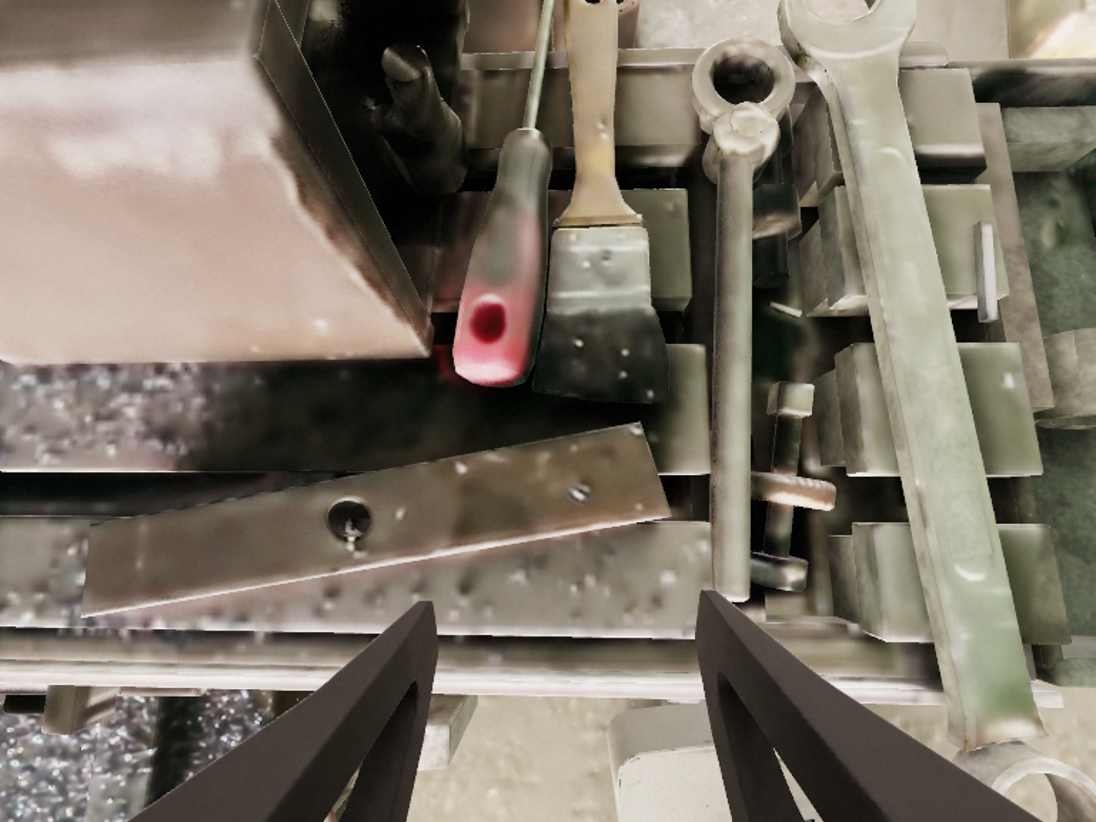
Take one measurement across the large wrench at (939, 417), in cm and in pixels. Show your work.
True size: about 25.1 cm
Opposite edges: (849, 21), (1021, 777)
Apparent size = sqrt((1021 - 849)^2 + (777 - 21)^2) = 775 px
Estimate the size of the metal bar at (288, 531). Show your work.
True size: about 17.9 cm
Opposite edges: (85, 567), (656, 469)
Apparent size = sqrt((656 - 85)^2 + (567 - 469)^2) = 579 px
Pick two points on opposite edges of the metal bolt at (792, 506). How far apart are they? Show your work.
True size: about 7.2 cm
Opposite edges: (791, 590), (795, 382)
Apparent size = sqrt((795 - 791)^2 + (590 - 382)^2) = 208 px
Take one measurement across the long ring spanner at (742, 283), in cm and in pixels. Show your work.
True size: about 21.0 cm
Opposite edges: (742, 37), (742, 601)
Apparent size = 601 - 37 = 564 px
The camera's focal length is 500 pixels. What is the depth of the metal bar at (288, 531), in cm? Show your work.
Depth = focal length * true size / apparent size = 500 * 17.9 / 579 = 15.5 cm
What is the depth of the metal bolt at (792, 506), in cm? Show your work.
Depth = focal length * true size / apparent size = 500 * 7.2 / 208 = 17.3 cm
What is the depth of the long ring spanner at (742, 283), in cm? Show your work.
Depth = focal length * true size / apparent size = 500 * 21.0 / 564 = 18.6 cm
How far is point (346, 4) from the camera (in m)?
0.20
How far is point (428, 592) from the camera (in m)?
0.17
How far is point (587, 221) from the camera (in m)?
0.18
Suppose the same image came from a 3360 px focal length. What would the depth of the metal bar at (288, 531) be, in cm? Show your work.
Depth = focal length * true size / apparent size = 3360 * 17.9 / 579 = 103.9 cm
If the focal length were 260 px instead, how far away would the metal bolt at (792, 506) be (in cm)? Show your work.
Depth = focal length * true size / apparent size = 260 * 7.2 / 208 = 9.0 cm
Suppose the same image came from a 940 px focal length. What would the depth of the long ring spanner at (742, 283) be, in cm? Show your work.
Depth = focal length * true size / apparent size = 940 * 21.0 / 564 = 35.0 cm
